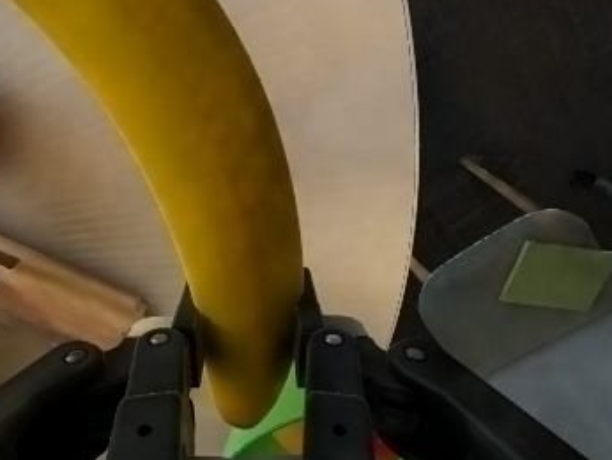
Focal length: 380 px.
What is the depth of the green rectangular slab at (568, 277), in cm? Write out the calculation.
Physical span: about 24.7 cm
Opposite edges: (512, 270), (604, 282)
Span in the image = sqrt((604 - 512)^2 + (282 - 270)^2) = 93 px
Depth = focal length * physical span / span in the image = 380 * 24.7 / 93 = 100.9 cm
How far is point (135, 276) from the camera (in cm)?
24.4
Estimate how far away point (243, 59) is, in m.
0.090
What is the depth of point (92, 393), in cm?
8.8
